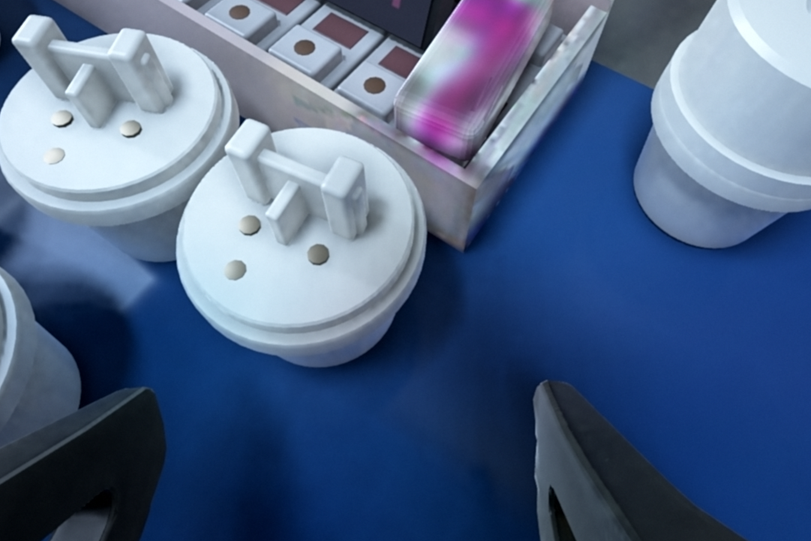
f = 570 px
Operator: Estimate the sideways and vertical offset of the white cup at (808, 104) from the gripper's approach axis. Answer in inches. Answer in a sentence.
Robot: The sideways and vertical offset from the gripper's axis to the white cup at (808, 104) is 3.3in to the right and 1.6in up.
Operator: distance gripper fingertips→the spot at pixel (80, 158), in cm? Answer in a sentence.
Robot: The distance separating the spot at pixel (80, 158) from the fingertips is 7.7cm.
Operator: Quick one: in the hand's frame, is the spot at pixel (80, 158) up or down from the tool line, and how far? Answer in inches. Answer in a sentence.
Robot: The TCP, moving up or down in gripper coordinates to center on the spot at pixel (80, 158), needs to go 1.1in up.
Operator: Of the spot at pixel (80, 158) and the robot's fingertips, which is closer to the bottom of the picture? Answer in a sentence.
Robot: The robot's fingertips are nearer the bottom of the picture than the spot at pixel (80, 158).
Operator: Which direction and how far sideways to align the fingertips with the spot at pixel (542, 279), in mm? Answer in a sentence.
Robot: To line the gripper up with the spot at pixel (542, 279), it needs to move 42mm to the right.
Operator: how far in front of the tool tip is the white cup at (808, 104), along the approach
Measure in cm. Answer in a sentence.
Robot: The gripper's remaining advance to be level with the white cup at (808, 104) is 3.5cm.
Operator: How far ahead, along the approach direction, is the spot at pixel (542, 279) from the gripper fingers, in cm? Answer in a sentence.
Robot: In the gripper's forward direction, the gap from the tips to the spot at pixel (542, 279) measures 6.3cm.
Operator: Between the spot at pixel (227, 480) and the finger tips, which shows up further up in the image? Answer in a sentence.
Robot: In the image, the finger tips appear further up.
